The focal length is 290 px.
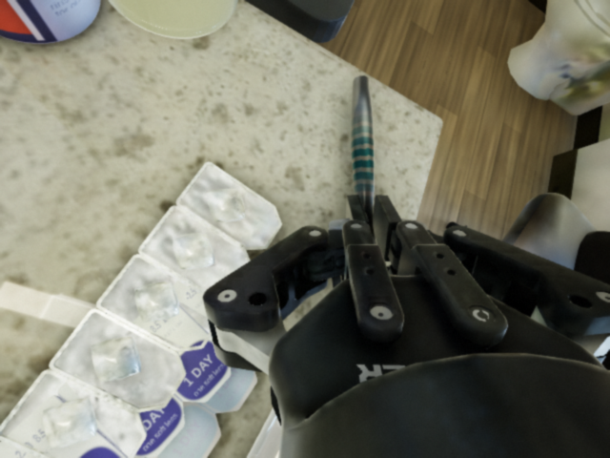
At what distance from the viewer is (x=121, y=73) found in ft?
0.53

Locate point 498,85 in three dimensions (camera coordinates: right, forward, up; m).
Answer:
(0.970, 1.482, 0.721)

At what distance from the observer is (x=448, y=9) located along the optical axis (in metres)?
1.45

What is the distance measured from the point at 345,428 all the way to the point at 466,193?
148.2 cm

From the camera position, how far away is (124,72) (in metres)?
0.16

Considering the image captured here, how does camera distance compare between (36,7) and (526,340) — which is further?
(36,7)

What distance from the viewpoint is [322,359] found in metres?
0.07

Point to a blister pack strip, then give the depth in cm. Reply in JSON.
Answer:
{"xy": [153, 368], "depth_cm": 14.0}

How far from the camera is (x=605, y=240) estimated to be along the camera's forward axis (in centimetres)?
81.6

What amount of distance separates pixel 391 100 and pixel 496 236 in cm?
139.4

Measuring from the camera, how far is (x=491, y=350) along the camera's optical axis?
0.243 feet

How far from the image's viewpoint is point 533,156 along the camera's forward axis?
4.874 feet

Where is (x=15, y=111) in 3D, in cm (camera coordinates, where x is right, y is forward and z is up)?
(-14.1, 14.3, 5.7)

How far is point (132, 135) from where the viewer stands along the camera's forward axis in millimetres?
158

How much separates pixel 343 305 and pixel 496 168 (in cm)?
161.7

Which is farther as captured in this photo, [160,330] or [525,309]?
[160,330]

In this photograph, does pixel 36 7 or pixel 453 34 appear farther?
pixel 453 34

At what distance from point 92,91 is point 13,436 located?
0.16 metres
